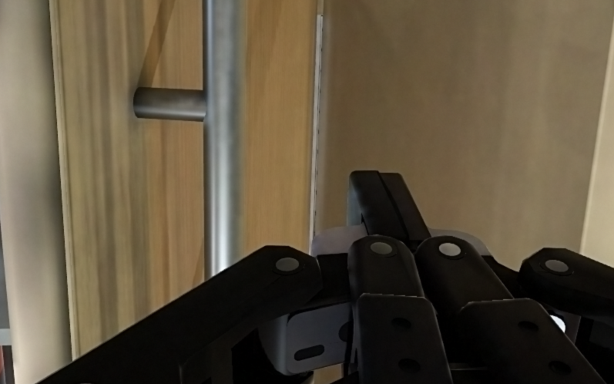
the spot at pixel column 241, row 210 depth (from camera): 8 inches.
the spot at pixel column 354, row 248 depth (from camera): 5 inches.
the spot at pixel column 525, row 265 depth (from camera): 5 inches.
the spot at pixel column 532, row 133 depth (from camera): 8 inches.
